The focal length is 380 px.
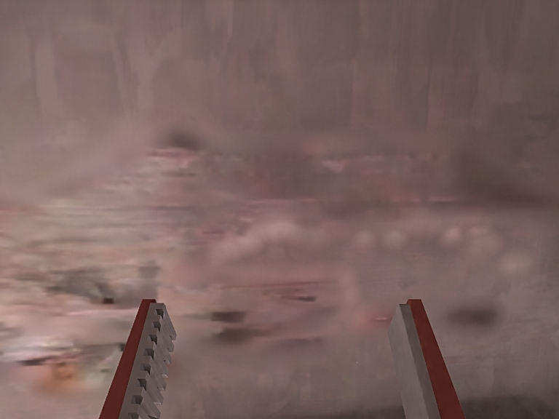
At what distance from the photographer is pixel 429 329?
0.106 metres

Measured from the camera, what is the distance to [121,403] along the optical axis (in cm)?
9.3

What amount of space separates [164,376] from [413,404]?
7.3 cm

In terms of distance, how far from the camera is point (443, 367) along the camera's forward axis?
9.9 cm

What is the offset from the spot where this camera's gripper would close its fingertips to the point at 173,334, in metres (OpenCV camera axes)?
(-0.035, 0.006, 0.003)

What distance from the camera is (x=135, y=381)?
96mm

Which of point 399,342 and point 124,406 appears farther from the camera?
point 399,342

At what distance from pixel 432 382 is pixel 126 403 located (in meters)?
0.077

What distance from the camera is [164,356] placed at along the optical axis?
0.373 feet

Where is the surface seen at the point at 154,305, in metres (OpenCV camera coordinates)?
(-0.037, 0.028, 0.112)

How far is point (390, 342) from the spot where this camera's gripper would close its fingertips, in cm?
3.6

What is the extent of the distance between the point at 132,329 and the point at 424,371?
8.0cm

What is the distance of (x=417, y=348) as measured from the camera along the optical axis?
0.103m

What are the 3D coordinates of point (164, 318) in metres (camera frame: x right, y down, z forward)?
(-0.035, 0.033, 0.114)

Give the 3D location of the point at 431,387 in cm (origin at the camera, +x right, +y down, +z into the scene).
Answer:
(3.9, 4.5, 9.6)

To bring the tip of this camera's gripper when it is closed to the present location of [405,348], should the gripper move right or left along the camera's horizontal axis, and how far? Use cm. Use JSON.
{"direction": "right", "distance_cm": 3.5}

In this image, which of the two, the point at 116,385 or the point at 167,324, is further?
the point at 167,324

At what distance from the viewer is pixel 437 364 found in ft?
0.326

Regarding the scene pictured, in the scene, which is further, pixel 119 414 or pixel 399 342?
pixel 399 342

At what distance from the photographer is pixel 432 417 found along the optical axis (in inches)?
3.58

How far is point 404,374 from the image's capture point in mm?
108

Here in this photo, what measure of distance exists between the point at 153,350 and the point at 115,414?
0.056 feet
